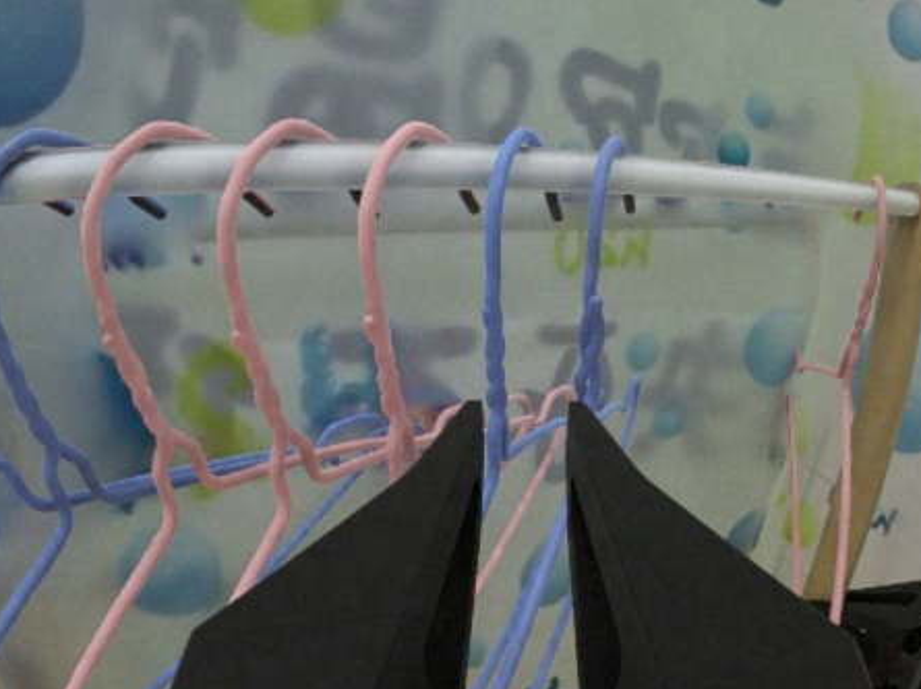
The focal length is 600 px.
How far should I advance the hand so its fingertips are level with the pink hanger seen at (135,139)?
23 millimetres

Are the gripper fingertips closer than 200 millimetres to the point at (499,648)? Answer yes or no.
Yes

what's the forward distance to the point at (116,168) from the fingertips along the approach axis
17 millimetres

Compared with the jaws, is the point at (116,168) on the left or the right?
Left

What's the approach-axis offset to the point at (255,340) from the fingertips?
18 millimetres

Left or right: where is the pink hanger seen at (135,139) relative to the jaws?
Left

Which way, and how far, should the hand shift sideways to be centered on the point at (255,340)?
Left 62 millimetres

